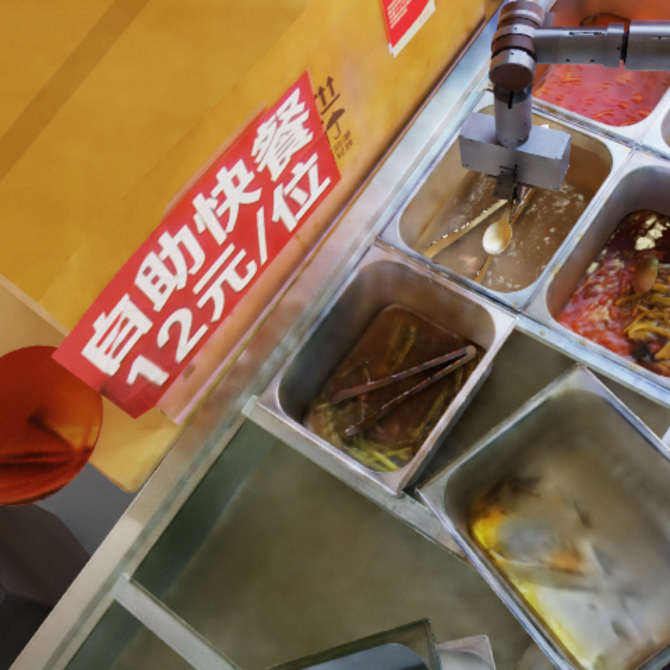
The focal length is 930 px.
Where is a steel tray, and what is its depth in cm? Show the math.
Pixel: (425, 325)
Edge pixels: (328, 452), (446, 279)
Span in pixels = sqrt((446 - 328)^2 + (452 - 279)^2) = 209 px
Actual span: about 32.4 cm
Depth = focal length * actual span / span in pixels = 930 * 32.4 / 209 = 144.2 cm
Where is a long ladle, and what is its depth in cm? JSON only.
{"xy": [651, 271], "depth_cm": 140.5}
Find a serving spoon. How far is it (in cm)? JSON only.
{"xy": [493, 237], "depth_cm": 141.5}
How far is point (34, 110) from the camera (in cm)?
124.4
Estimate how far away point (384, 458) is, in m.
1.476
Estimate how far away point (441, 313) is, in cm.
151.7
